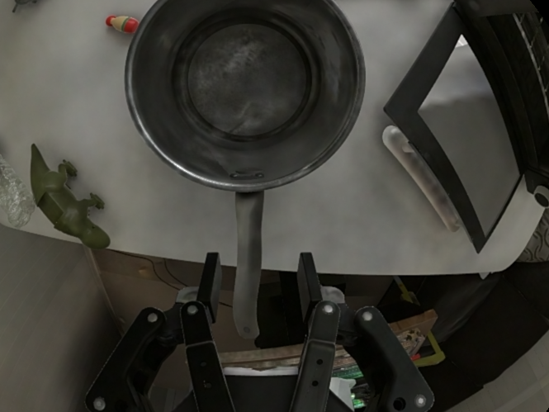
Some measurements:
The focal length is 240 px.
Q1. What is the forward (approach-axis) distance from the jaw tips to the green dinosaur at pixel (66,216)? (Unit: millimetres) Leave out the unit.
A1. 63

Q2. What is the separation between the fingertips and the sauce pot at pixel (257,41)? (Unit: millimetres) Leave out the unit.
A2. 185

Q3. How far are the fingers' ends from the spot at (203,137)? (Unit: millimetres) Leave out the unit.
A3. 131

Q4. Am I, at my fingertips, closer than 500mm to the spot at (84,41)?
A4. Yep

